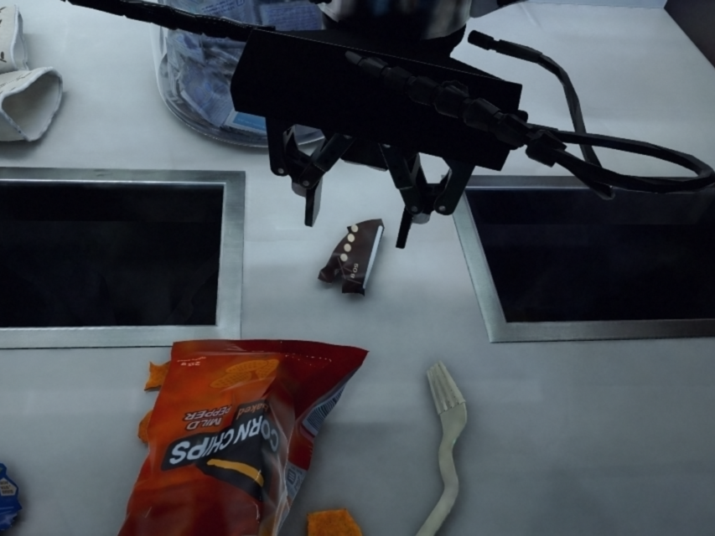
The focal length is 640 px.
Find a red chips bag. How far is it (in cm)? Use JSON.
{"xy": [220, 458], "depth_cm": 31.6}
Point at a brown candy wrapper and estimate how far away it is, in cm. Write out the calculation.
Location: (349, 255)
Edge pixels: (335, 248), (373, 259)
Size in the image = √((373 - 335)² + (259 - 248)²) = 40 px
Physical size ≈ 3.2 cm
Distance = focal length × physical size / size in the image = 640 × 3.2 / 40 = 51.2 cm
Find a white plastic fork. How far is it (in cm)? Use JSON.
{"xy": [454, 429], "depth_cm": 40.7}
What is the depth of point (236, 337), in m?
0.452
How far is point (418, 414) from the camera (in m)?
0.426
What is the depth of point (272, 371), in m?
0.370
